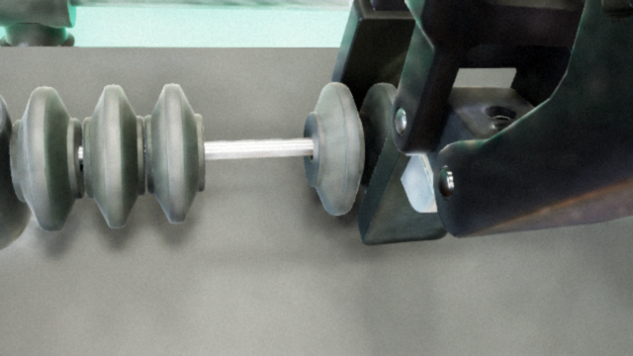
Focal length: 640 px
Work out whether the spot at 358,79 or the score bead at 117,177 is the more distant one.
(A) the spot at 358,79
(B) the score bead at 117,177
(A)
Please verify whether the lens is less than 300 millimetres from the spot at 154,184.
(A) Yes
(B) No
(A)
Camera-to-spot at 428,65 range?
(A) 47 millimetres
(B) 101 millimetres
(B)
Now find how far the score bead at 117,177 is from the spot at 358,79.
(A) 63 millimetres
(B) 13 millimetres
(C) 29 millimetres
(A)
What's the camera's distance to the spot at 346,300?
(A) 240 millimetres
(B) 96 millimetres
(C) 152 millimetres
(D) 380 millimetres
(C)
